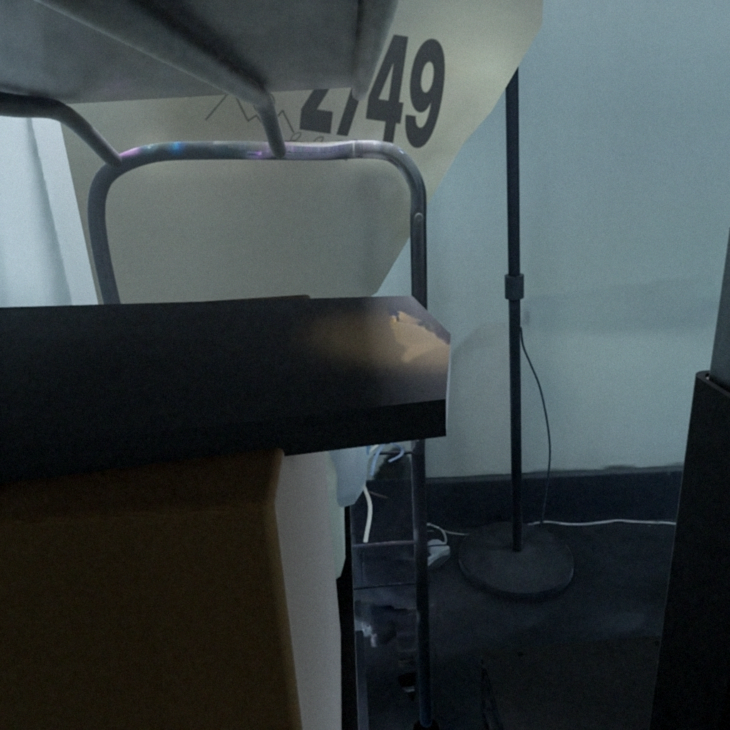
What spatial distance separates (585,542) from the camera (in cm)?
163.7

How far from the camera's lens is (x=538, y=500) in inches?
66.90

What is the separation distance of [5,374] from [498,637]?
134.5 cm

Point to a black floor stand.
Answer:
[503, 559]

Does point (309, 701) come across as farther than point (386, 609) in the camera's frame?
No

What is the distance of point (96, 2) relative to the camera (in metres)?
0.170

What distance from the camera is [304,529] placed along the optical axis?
0.216 meters

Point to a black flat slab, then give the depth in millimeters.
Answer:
(83, 405), 184 millimeters

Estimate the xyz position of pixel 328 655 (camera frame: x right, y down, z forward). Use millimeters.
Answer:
(-18, 142, 299)

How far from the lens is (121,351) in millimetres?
235

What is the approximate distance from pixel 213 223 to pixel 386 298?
576mm

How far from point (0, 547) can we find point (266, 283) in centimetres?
71.1

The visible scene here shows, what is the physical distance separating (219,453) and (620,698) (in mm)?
938

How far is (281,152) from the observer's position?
0.732m

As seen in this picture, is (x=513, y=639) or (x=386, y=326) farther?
(x=513, y=639)

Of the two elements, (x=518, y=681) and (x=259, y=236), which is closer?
(x=259, y=236)

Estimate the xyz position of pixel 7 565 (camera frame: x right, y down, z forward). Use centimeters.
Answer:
(-8.6, 4.8, 14.7)

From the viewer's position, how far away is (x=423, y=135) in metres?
0.780

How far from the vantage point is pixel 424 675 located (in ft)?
3.453
